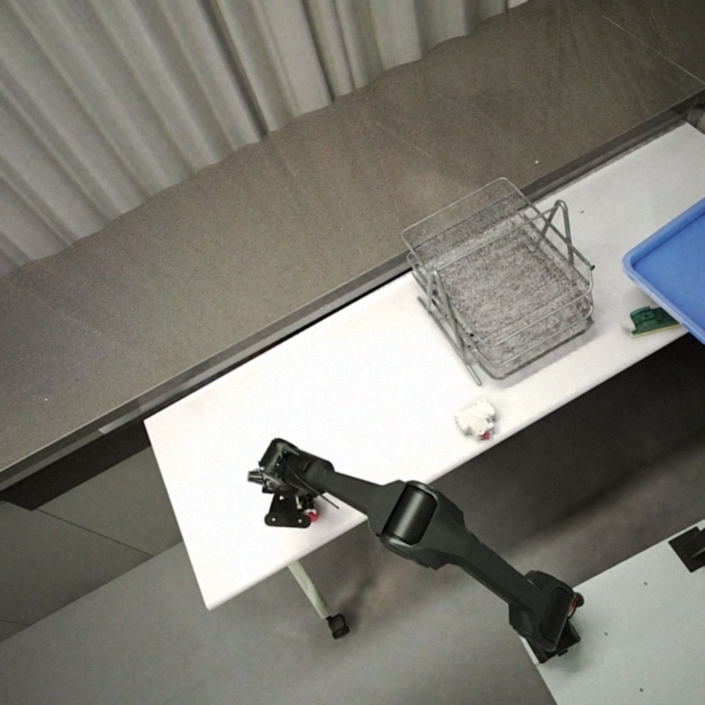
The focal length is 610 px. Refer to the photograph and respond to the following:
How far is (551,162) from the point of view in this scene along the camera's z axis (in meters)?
1.445

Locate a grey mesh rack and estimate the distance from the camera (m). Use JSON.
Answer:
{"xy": [573, 299], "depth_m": 1.185}

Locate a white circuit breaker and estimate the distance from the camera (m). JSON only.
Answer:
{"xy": [470, 423], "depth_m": 1.240}

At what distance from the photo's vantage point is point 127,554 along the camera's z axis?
198.3cm

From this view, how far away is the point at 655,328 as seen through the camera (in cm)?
126.6

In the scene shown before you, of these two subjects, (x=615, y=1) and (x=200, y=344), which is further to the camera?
(x=615, y=1)

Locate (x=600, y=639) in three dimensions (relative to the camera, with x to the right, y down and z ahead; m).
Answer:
(0.423, 0.491, 1.039)

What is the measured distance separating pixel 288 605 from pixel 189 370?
0.930 m

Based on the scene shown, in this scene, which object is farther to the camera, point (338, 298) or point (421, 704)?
point (421, 704)

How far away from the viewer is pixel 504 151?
149.5cm

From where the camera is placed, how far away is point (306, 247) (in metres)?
1.489

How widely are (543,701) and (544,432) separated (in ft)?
2.554

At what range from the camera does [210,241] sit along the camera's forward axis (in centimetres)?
157.4

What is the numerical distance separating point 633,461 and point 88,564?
68.44 inches

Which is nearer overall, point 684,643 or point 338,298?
point 684,643

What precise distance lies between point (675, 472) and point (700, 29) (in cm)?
122.8

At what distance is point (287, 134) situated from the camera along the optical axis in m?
1.712

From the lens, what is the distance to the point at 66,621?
2.048m

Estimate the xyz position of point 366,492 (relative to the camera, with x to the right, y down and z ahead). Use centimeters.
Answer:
(2.0, 19.8, 86.0)
